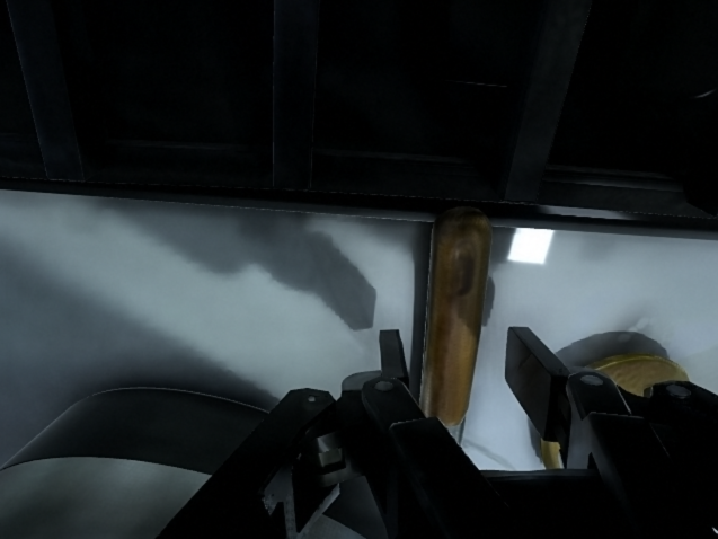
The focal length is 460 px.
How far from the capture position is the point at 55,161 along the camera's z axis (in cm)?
11.4

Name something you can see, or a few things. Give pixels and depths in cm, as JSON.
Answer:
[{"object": "cast iron grate", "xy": [535, 69], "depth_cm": 10.7}]

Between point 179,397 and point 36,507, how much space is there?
60 millimetres

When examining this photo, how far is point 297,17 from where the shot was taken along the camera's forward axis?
101 mm

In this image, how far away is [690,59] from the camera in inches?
6.25

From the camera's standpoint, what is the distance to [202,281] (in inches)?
6.63

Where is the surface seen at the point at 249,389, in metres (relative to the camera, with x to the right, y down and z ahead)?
(-0.046, 0.051, 0.193)

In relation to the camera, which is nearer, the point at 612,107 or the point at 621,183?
the point at 621,183

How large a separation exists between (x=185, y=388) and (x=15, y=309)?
0.069 m

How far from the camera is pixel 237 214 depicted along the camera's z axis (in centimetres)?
15.7

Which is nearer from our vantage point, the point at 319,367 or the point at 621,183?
the point at 621,183

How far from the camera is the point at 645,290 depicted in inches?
6.91

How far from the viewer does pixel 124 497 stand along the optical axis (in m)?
0.138

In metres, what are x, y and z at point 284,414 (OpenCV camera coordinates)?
(-0.018, 0.034, 0.108)

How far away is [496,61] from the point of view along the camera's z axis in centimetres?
15.7

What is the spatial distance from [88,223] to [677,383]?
18.5cm

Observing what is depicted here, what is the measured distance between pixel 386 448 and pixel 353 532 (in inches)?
3.63

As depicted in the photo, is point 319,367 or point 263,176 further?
point 319,367
